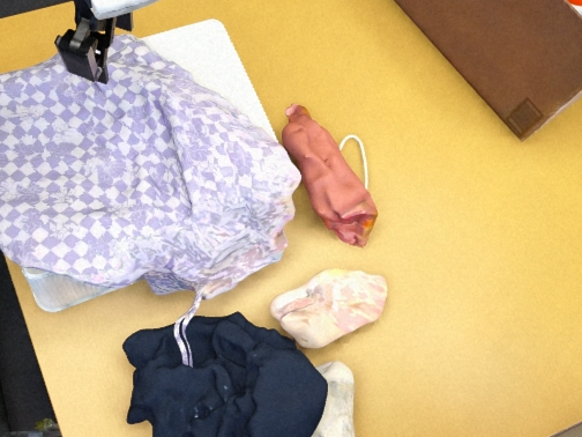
Q1. Calculate the distance from pixel (529, 402) to the salmon-red crumpled fabric seen at (322, 187). Tell me briefly.
A1. About 446 mm.

Q2. Which is nearest the camera out of the dark navy clothing seen at (244, 399) and the peach cloth seen at (344, 300)? Answer in a sentence.
A2. The dark navy clothing is nearer the lens.

Q3. Which object lies further away from the lens, pixel (208, 242) or pixel (408, 215)? Tell me briefly.
A3. Looks like pixel (408, 215).

Q4. I'd like the distance from the camera to the salmon-red crumpled fabric seen at (322, 187). Answer in a sentence.
A4. It's 997 mm away.

Q5. camera to pixel (561, 342) distance pls
Tell me briefly.
A5. Roughly 1069 mm.

